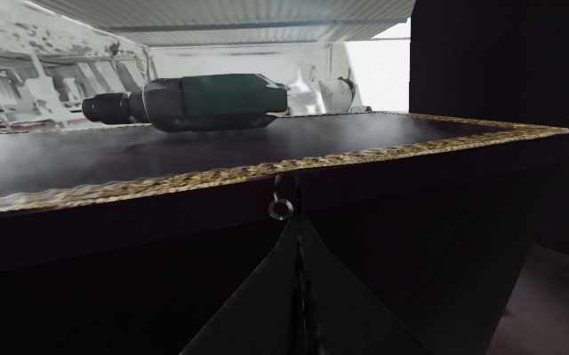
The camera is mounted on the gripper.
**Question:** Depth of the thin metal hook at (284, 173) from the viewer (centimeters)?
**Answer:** 10.1 centimeters.

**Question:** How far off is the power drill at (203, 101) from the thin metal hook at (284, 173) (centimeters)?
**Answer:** 19.3 centimeters.

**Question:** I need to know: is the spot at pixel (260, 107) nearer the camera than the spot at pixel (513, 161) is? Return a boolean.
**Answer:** False

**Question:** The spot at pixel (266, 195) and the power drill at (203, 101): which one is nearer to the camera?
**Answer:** The spot at pixel (266, 195).

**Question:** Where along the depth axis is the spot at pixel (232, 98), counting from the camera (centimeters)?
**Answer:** 24.9 centimeters.

